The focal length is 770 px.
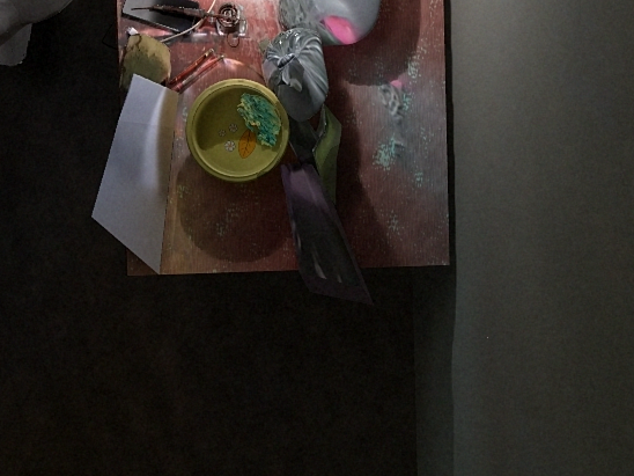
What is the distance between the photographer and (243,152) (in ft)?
5.901

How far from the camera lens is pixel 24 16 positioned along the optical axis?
143.7 centimetres

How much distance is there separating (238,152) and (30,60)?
915 mm

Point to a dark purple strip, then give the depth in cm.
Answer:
(327, 258), 176.7 cm

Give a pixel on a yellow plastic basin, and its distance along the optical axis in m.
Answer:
(244, 154), 1.799 m

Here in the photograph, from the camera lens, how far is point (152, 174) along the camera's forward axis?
5.735 ft

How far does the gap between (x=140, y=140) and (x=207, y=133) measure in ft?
0.510

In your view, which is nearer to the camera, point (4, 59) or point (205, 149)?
point (205, 149)

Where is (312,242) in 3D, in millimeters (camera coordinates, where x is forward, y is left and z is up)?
(1761, 9, -10)

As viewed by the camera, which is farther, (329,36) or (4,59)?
(4,59)

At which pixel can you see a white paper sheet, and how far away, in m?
[142, 127], 1.737 m

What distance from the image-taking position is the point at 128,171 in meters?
1.746

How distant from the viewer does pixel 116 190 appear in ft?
5.740

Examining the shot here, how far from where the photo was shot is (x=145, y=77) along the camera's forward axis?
1750mm

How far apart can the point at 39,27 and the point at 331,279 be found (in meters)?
1.268

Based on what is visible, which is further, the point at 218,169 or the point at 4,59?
the point at 4,59

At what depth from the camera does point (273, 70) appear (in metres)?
1.697

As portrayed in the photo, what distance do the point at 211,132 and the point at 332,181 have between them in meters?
0.311

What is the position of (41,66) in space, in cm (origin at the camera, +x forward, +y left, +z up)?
(240.9, 87.1, 54.1)

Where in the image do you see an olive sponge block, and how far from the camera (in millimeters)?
[145, 53], 1746 millimeters

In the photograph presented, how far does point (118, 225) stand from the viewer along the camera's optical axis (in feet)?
5.763
